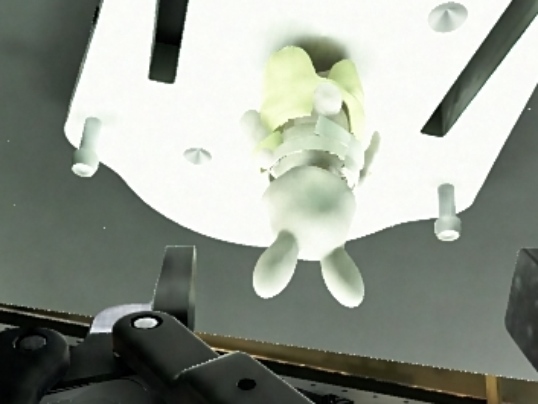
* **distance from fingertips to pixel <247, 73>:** 11.8 cm.
